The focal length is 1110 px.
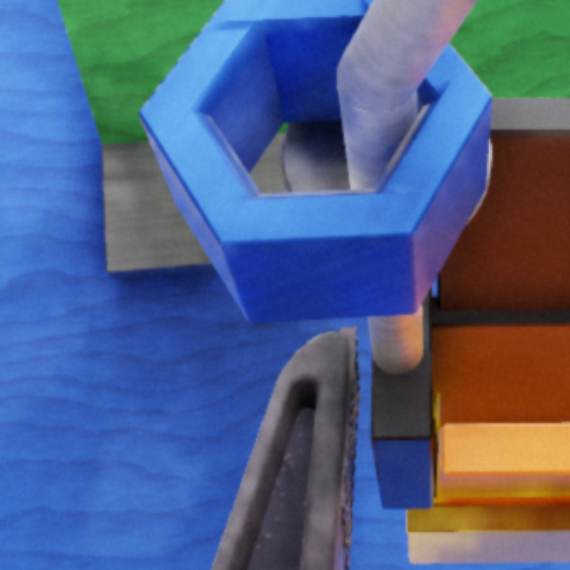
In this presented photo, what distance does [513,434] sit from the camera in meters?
0.082

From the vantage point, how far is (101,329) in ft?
0.836

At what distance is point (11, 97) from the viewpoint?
0.266 metres

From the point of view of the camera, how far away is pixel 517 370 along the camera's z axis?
0.123m

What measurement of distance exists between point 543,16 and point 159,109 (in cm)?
16.7

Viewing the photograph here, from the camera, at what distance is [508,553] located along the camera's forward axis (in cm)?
14.4

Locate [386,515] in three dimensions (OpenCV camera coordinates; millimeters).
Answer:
(22, 50, 246)

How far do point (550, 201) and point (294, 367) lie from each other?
1.45 inches

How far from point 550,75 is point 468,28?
2.7 cm

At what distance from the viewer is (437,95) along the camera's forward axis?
0.070m

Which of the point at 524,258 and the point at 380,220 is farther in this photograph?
the point at 524,258

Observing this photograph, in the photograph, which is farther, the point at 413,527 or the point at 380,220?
the point at 413,527

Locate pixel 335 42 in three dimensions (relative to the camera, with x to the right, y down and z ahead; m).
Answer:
(0.003, -0.017, 0.075)

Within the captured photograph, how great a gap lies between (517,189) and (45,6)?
19.8 cm

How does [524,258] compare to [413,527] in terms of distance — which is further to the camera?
[413,527]

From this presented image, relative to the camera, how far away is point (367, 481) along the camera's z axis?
0.248 meters

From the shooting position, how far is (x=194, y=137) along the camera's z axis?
0.233ft
